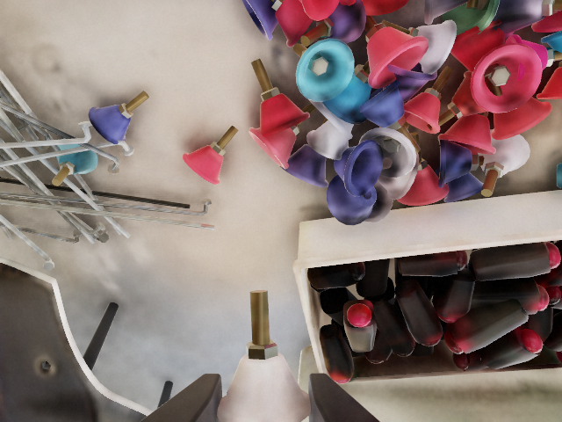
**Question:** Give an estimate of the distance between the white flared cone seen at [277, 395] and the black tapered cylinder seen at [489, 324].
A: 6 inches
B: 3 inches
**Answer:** A: 6 inches

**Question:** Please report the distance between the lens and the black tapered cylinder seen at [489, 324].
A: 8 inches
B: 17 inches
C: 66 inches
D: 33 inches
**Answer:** A: 8 inches

